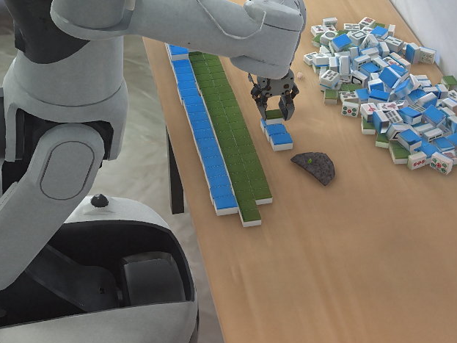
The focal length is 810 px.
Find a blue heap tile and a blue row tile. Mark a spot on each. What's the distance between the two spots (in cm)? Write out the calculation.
Blue heap tile: at (436, 114), depth ≈ 179.0 cm
Blue row tile: at (214, 161), depth ≈ 170.3 cm
Gap across the image ≈ 50.1 cm
Depth gap = 179.0 - 170.3 = 8.7 cm
Straight-line distance = √(gap across the image² + depth gap²) = √(50.1² + 8.7²) = 50.8 cm
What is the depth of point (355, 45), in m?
2.033
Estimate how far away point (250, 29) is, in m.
1.253
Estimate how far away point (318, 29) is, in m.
2.116
